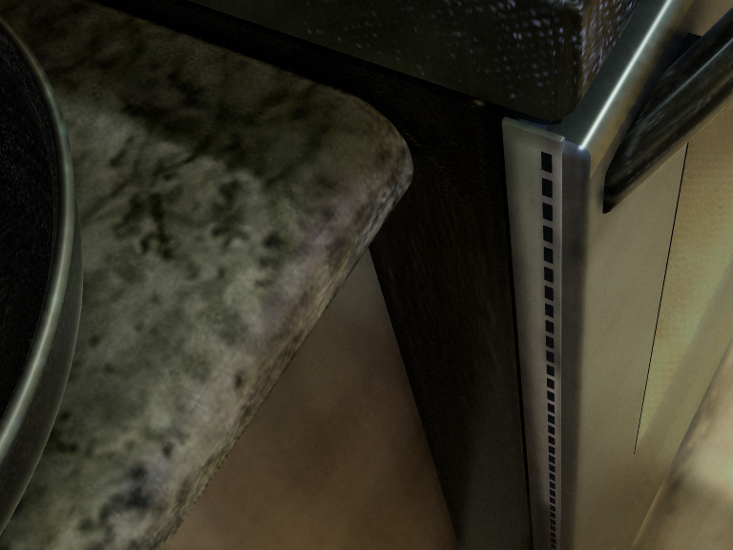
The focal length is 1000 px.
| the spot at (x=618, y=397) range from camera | 51.7 cm. |
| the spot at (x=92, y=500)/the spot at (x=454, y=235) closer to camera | The spot at (x=92, y=500). |
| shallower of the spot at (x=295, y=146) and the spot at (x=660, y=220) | The spot at (x=295, y=146). |
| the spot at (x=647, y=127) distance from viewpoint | 30.4 cm. |
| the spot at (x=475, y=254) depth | 35.9 cm. |
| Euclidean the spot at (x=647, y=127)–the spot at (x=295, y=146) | 10.6 cm. |
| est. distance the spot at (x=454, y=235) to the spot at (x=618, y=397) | 20.4 cm. |
